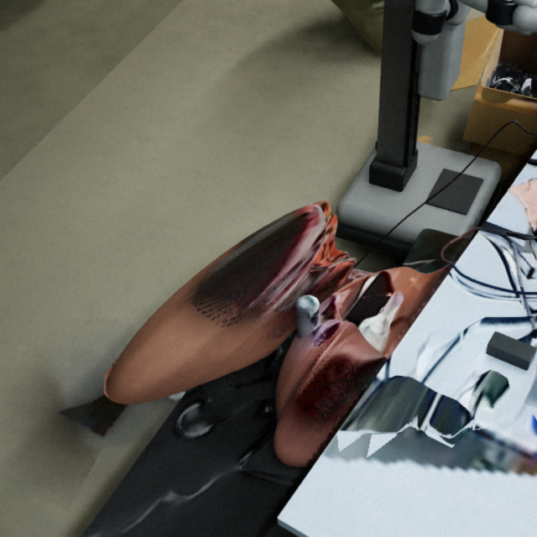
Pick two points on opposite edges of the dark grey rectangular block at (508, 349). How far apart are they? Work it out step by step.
Physical size ≈ 10.1 cm
Endpoints: (488, 341), (533, 360)
Apparent size = √((533 - 488)² + (360 - 341)²) = 49 px
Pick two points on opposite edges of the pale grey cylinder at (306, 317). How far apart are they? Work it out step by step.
Physical size ≈ 5.4 cm
Endpoints: (297, 317), (318, 317)
Apparent size = 318 - 297 = 21 px
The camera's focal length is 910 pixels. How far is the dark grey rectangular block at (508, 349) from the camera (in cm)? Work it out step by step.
Distance from the camera = focal length × physical size / apparent size = 910 × 10.1 / 49 = 187.6 cm
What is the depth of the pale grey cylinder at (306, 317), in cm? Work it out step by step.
Distance from the camera = focal length × physical size / apparent size = 910 × 5.4 / 21 = 234.0 cm
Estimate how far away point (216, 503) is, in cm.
213.1
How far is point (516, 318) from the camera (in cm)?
205.9
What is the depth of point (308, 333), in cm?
229.8
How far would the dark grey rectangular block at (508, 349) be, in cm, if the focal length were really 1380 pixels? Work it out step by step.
Distance from the camera = focal length × physical size / apparent size = 1380 × 10.1 / 49 = 284.4 cm
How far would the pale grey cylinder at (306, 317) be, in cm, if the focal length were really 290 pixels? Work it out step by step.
Distance from the camera = focal length × physical size / apparent size = 290 × 5.4 / 21 = 74.6 cm
